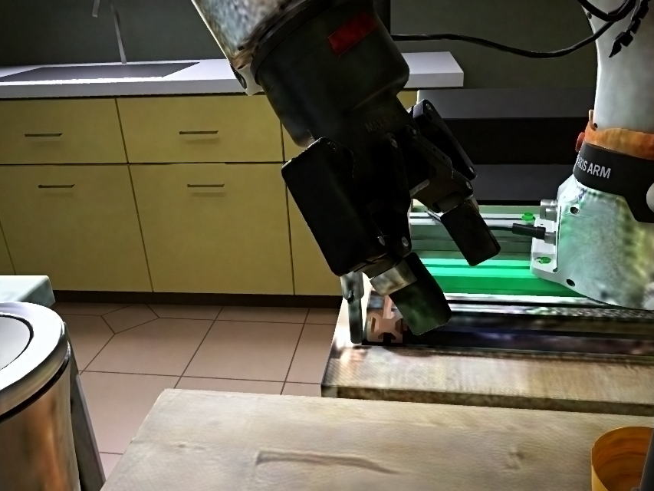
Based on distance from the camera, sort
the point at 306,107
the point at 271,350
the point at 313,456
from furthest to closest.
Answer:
the point at 271,350 > the point at 313,456 > the point at 306,107

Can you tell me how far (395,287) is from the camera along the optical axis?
0.876 feet

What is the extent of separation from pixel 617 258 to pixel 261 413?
1.162 ft

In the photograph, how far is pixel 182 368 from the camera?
78.19 inches

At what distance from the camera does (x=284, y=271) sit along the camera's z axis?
2165mm

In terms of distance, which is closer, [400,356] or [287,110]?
[287,110]

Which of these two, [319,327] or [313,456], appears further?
[319,327]

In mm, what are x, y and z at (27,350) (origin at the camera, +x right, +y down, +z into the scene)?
(-89, 31, 170)

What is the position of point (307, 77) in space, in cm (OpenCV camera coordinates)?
(-1.0, -8.2, 27.9)

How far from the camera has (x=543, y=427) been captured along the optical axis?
394 millimetres

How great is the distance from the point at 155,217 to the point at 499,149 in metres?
1.416

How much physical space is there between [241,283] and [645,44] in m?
1.869

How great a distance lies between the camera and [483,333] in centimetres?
55.2

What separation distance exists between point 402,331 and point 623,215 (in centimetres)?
22.8

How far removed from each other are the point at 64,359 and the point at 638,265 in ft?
1.654

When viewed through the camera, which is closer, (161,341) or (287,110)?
(287,110)

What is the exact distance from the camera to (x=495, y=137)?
1102mm

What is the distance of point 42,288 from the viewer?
24.64 inches

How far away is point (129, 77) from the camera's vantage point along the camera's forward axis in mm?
2019

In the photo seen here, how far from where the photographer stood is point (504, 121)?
108.7 centimetres

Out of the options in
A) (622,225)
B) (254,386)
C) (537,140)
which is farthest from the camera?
(254,386)

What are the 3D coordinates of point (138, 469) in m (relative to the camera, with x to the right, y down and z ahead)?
(-0.124, 0.147, 0.377)

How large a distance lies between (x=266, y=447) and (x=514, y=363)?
264 mm
